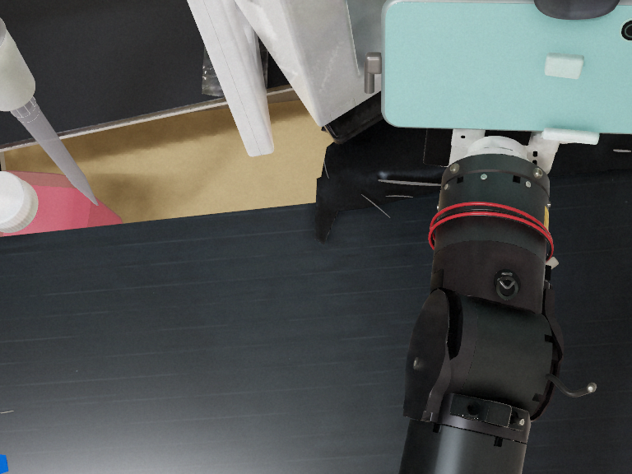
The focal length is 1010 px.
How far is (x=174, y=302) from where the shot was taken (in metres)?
0.726

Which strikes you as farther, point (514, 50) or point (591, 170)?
point (591, 170)

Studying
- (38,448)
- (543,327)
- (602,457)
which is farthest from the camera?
(38,448)

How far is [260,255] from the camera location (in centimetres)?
72.6

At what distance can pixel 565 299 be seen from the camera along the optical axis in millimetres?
693

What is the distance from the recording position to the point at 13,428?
0.719 metres

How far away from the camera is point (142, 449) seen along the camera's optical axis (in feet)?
2.314

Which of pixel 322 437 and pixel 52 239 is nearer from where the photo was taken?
pixel 322 437

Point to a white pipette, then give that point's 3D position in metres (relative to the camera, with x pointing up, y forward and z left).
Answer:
[1,56], at (0.105, 0.590, 0.183)

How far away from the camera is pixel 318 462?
2.260 feet

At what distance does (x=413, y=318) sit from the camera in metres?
0.703

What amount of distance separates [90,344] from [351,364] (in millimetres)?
189

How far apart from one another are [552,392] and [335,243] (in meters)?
0.268

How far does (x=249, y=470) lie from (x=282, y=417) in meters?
0.042

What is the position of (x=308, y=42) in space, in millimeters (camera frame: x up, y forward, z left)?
(108, 565, 4)

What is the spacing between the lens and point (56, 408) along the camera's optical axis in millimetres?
719

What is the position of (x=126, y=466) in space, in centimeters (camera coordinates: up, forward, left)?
(-15.9, 70.4, 13.2)

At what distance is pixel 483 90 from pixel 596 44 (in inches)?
2.30
